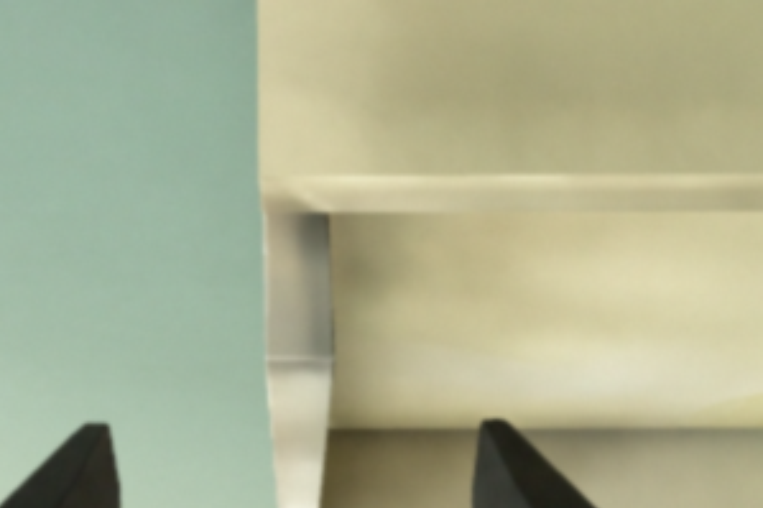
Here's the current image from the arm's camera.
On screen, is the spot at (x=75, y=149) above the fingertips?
Yes.
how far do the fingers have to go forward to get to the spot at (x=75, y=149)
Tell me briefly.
The axial distance from the jaws to the spot at (x=75, y=149) is 7.2cm.
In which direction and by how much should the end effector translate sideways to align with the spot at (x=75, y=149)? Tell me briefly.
Taken left-right from the claw, the spot at (x=75, y=149) is located 4.1cm left.
